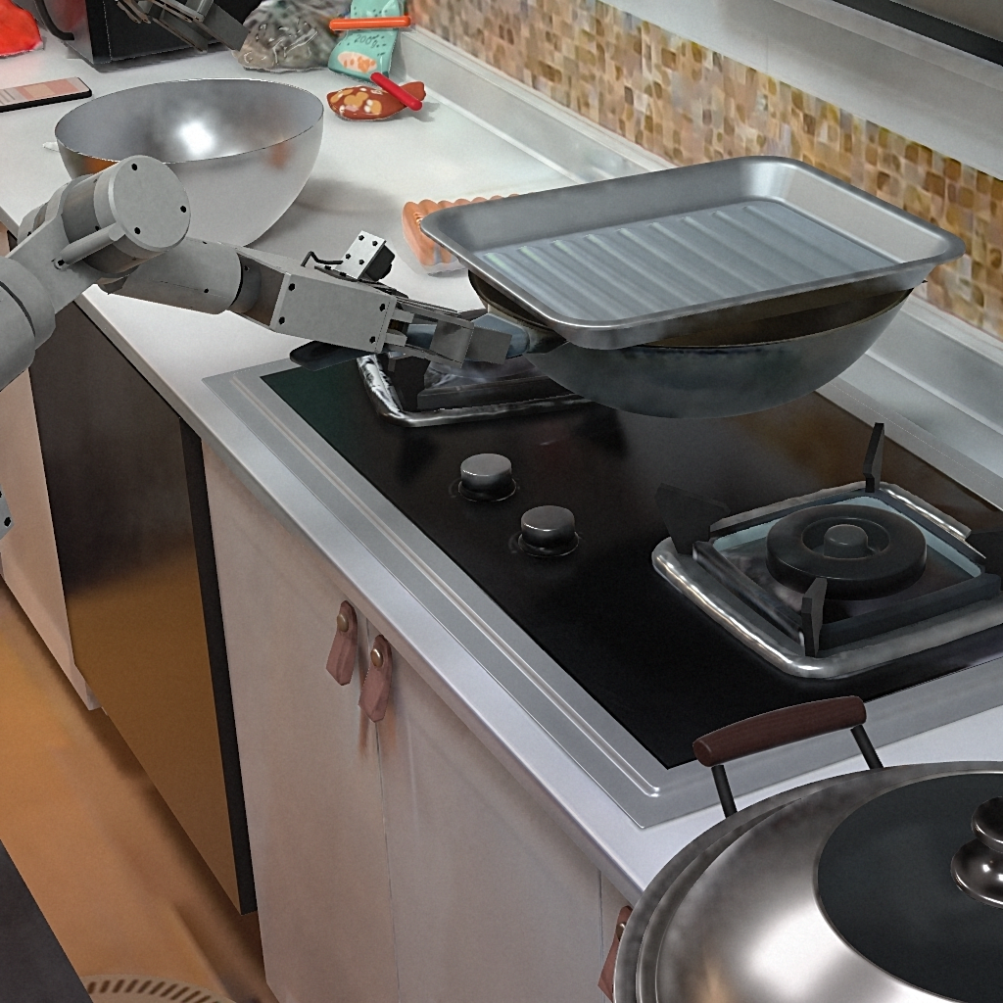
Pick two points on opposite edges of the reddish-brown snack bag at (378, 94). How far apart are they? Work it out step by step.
Actual size: about 11.8 cm
Edges: (330, 107), (423, 84)
Size in the image = sqrt((423 - 330)^2 + (107 - 84)^2) = 96 px
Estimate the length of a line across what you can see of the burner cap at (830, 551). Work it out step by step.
Actual size: about 11.7 cm
Edges: (765, 551), (926, 551)
Size in the image = 926 - 765 = 161 px
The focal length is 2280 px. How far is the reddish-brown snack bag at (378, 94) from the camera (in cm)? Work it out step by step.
Distance = focal length * actual size / size in the image = 2280 * 11.8 / 96 = 280.2 cm
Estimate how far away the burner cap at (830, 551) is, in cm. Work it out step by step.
Distance = focal length * actual size / size in the image = 2280 * 11.7 / 161 = 165.7 cm
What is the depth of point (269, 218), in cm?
238.1
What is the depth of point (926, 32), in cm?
180.3
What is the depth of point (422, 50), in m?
2.85
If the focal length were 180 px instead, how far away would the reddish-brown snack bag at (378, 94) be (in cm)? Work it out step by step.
Distance = focal length * actual size / size in the image = 180 * 11.8 / 96 = 22.1 cm
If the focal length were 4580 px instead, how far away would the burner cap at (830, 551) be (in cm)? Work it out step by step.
Distance = focal length * actual size / size in the image = 4580 * 11.7 / 161 = 332.8 cm
